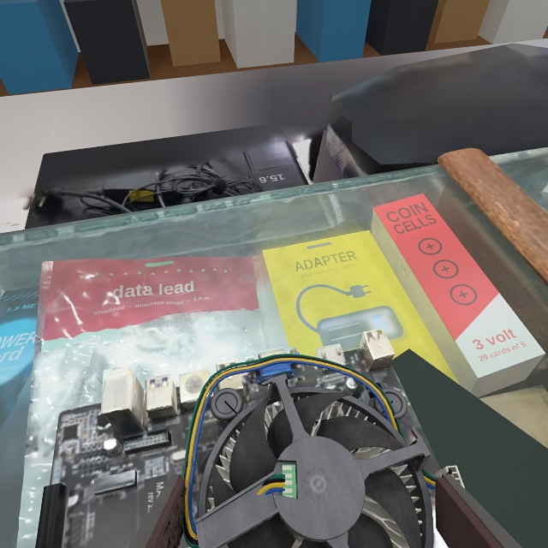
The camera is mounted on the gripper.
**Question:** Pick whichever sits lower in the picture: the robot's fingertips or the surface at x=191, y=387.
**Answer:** the robot's fingertips

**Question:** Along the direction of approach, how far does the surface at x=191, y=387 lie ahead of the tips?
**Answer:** approx. 2 inches

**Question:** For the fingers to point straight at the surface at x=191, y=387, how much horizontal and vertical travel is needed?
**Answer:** 2 inches to the left, then 1 inch up

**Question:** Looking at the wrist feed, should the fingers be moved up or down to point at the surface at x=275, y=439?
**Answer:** up

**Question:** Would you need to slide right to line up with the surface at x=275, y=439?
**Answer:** no

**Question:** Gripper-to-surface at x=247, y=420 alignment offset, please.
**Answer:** 1 inch to the left, then 1 inch up

